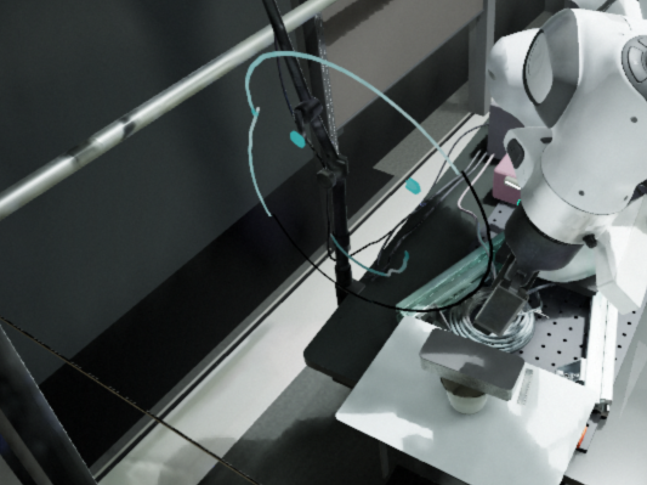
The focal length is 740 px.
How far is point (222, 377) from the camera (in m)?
2.049
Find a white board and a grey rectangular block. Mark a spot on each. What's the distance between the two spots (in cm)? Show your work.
White board: pixel (526, 477), depth ≈ 91.8 cm
Grey rectangular block: pixel (497, 367), depth ≈ 92.5 cm
Gap across the image ≈ 13.9 cm
Depth gap = 92.5 − 91.8 = 0.7 cm
Total distance = √(gap across the image² + depth gap²) = √(13.9² + 0.7²) = 13.9 cm
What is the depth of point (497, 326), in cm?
73.8
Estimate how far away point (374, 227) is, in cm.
248.5
